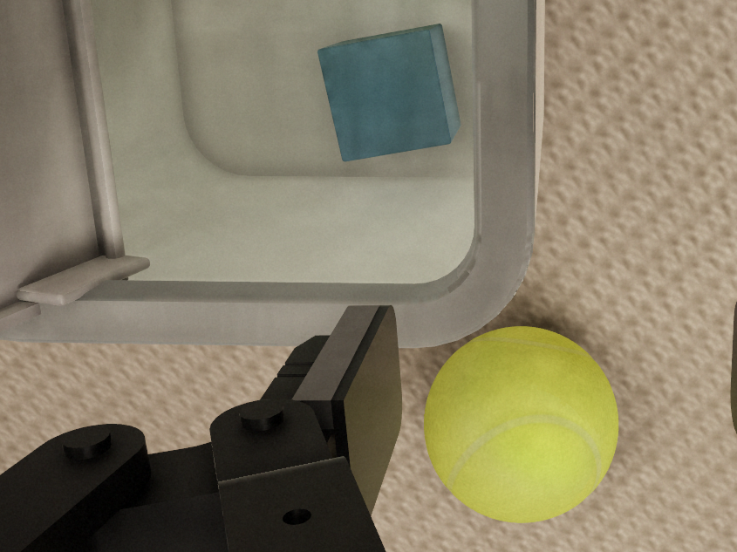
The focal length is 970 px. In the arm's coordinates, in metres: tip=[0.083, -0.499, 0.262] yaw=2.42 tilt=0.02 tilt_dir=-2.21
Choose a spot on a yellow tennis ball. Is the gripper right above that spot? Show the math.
Yellow tennis ball: at (510, 398)
Going straight down, the gripper lands at: (559, 148)
Offset right in the picture ≈ -0.016 m
Offset up in the picture ≈ -0.068 m
Picture right, in the arm's axes = (cos(yaw), sin(yaw)) = (cos(2.42), sin(2.42)) = (-0.751, 0.661)
Picture up, in the arm's axes = (-sin(yaw), cos(yaw)) = (-0.661, -0.751)
Move = offset right * picture right + offset up * picture up = -0.016 * (-0.751, 0.661) + (-0.068) * (-0.661, -0.751) = (0.057, 0.040) m
New position = tip + move = (0.083, -0.499) + (0.057, 0.040) = (0.140, -0.459) m
Length of the move = sqrt(0.057^2 + 0.040^2) = 0.070 m
Lined up (within 0.02 m)? 0.070 >= 0.02, so no
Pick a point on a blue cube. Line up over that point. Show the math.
Blue cube: at (376, 103)
Going straight down, the gripper lands at: (559, 148)
Offset right in the picture ≈ -0.055 m
Offset up in the picture ≈ 0.022 m
Picture right, in the arm's axes = (cos(yaw), sin(yaw)) = (cos(2.42), sin(2.42)) = (-0.751, 0.661)
Picture up, in the arm's axes = (-sin(yaw), cos(yaw)) = (-0.661, -0.751)
Move = offset right * picture right + offset up * picture up = -0.055 * (-0.751, 0.661) + 0.022 * (-0.661, -0.751) = (0.027, -0.053) m
New position = tip + move = (0.083, -0.499) + (0.027, -0.053) = (0.110, -0.552) m
Length of the move = sqrt(0.027^2 + (-0.053)^2) = 0.059 m
Lined up before moving (within 0.02 m)? 0.059 >= 0.02, so no
